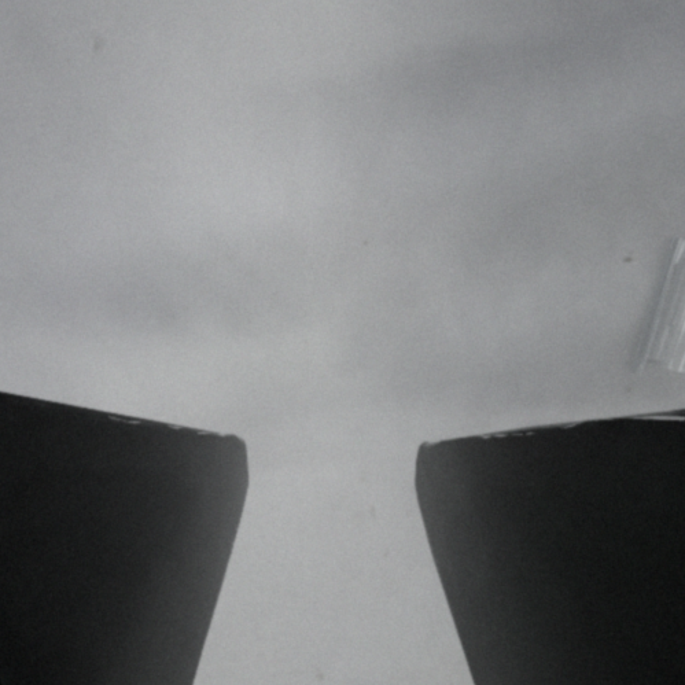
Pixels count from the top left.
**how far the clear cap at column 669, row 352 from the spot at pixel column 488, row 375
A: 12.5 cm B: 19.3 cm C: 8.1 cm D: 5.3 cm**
D

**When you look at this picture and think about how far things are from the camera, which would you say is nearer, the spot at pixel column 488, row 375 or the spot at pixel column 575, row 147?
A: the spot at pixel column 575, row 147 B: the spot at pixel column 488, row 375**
A

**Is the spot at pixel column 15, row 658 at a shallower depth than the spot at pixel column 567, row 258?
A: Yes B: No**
A

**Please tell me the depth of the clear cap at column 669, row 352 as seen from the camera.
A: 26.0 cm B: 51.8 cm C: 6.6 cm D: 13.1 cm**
D

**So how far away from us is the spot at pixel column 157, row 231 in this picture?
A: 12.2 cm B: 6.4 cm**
A

